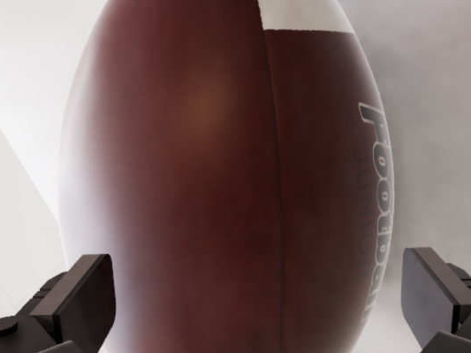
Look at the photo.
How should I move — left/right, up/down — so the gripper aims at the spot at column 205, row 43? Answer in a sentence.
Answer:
For the TCP to aim directly at the spot at column 205, row 43, the required in-plane correction is 1.7 cm to the left and 6.8 cm up.
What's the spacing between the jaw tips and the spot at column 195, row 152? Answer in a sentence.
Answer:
Measured from the fingertips, the spot at column 195, row 152 is 4.2 cm away.
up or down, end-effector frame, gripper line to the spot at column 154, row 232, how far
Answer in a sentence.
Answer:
For the arm to point straight at the spot at column 154, row 232, its up/down shift in the gripper's own frame is 0.9 cm up.
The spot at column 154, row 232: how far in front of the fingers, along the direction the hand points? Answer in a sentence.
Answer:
Along the tool axis, the spot at column 154, row 232 sits beyond the tool tip by 1.1 cm.
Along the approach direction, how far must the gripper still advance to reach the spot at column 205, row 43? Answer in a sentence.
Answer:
The along-axis distance from the fingertips to the spot at column 205, row 43 works out to 2.4 cm.
